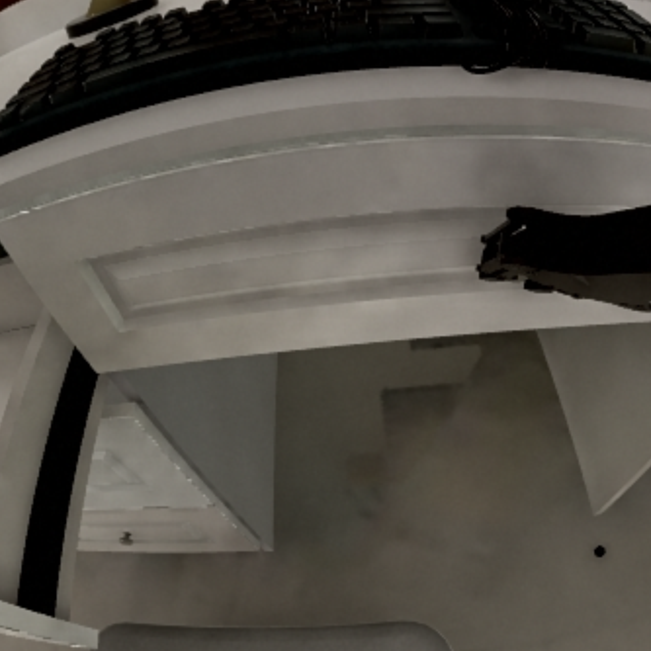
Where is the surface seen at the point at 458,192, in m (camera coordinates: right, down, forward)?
(0.066, -0.069, 0.237)

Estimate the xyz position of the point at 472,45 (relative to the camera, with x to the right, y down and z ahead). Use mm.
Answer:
(72, -148, 218)

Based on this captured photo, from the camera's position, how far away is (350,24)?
0.739 ft

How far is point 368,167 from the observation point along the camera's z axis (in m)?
0.23

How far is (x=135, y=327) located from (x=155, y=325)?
15 millimetres

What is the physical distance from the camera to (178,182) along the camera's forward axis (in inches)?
9.02

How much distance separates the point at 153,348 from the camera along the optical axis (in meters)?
0.33

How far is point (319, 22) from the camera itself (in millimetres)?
231

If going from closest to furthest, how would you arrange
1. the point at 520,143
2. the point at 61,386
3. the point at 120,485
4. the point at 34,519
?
the point at 520,143, the point at 34,519, the point at 61,386, the point at 120,485

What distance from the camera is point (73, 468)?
32.0 centimetres

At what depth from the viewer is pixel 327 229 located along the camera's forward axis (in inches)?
10.35

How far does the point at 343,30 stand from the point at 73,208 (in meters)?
0.17

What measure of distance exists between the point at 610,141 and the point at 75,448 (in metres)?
0.40

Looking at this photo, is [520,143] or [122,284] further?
[122,284]

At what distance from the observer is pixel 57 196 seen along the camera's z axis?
0.764 ft

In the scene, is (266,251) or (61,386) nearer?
(266,251)
